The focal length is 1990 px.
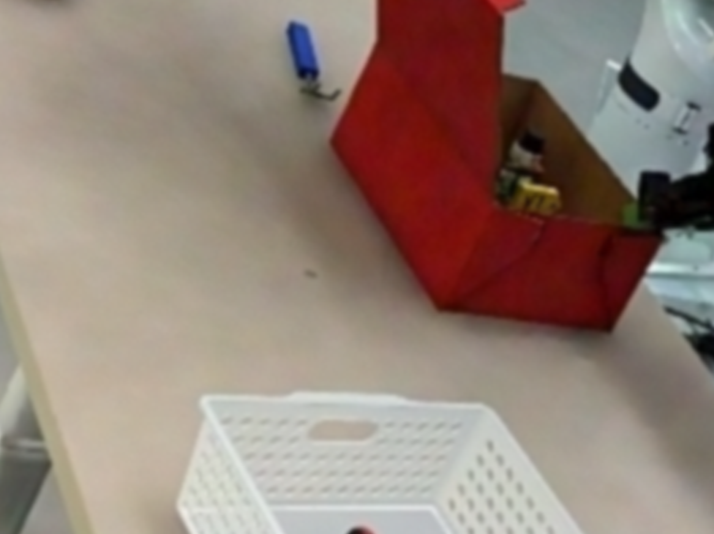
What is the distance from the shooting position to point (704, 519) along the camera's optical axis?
1.401 metres

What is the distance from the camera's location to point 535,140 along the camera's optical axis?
5.315ft

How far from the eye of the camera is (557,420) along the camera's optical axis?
142.7 centimetres

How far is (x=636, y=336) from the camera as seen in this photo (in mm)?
1593

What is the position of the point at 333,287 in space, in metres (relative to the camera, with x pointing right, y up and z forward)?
(-0.017, -0.015, 1.450)

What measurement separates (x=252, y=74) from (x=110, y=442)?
0.574m

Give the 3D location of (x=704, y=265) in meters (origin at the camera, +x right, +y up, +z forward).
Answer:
(0.366, 0.001, 2.084)

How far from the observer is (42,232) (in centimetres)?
134.7

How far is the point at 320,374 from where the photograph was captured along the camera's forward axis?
4.412 ft

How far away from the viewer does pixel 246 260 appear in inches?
56.30

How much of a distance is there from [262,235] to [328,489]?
0.933 ft

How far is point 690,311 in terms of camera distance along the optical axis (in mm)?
2031

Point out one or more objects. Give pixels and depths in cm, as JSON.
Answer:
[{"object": "open box", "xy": [470, 241], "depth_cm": 145.8}]

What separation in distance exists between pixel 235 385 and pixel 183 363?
0.118 ft
